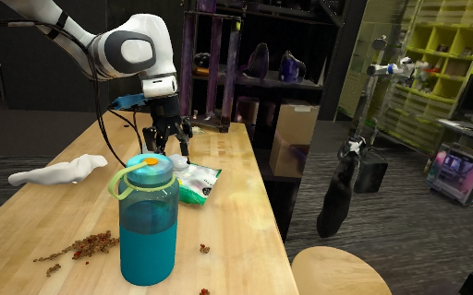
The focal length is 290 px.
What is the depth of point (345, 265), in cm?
104.0
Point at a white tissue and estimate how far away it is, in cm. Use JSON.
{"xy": [78, 173], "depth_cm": 69.7}
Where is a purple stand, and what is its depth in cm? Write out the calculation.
Pixel: (231, 72)
Endpoints: (181, 61), (236, 69)
Size in the image = √((236 - 181)² + (69 - 61)²) = 56 px
True size ≈ 22.1 cm
Distance from the camera = focal length · true size / size in the image = 290 · 22.1 / 56 = 114.4 cm
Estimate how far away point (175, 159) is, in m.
0.73
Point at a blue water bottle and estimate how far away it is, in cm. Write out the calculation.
Pixel: (156, 203)
Endpoints: (119, 227), (177, 218)
Size in the image = √((177 - 119)² + (227 - 218)²) = 59 px
True size ≈ 8.8 cm
Distance from the camera = focal length · true size / size in the image = 290 · 8.8 / 59 = 43.3 cm
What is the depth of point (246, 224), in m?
0.66
